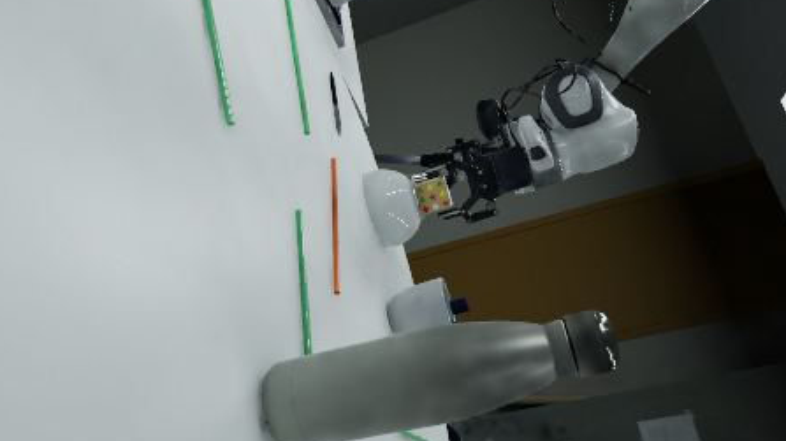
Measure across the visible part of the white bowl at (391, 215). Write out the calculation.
Actual size ≈ 13.7 cm
Edge pixels: (384, 168), (402, 242)
Size in pixels = sqrt((402 - 384)^2 + (242 - 168)^2) = 76 px
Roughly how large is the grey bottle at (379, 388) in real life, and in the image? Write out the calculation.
Actual size ≈ 22.0 cm
Edge pixels: (262, 414), (569, 346)
Size in pixels = sqrt((569 - 262)^2 + (414 - 346)^2) = 314 px
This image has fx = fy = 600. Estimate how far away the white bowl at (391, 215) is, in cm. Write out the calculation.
Distance = focal length * actual size / size in pixels = 600 * 13.7 / 76 = 108.2 cm
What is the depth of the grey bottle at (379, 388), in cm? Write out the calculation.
Distance = focal length * actual size / size in pixels = 600 * 22.0 / 314 = 42.0 cm
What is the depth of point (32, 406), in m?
0.249
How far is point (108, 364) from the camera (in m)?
0.300
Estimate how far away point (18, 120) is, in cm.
28.6
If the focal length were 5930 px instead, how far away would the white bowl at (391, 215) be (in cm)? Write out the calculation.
Distance = focal length * actual size / size in pixels = 5930 * 13.7 / 76 = 1069.0 cm
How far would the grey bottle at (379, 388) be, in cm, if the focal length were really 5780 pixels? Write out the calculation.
Distance = focal length * actual size / size in pixels = 5780 * 22.0 / 314 = 405.0 cm
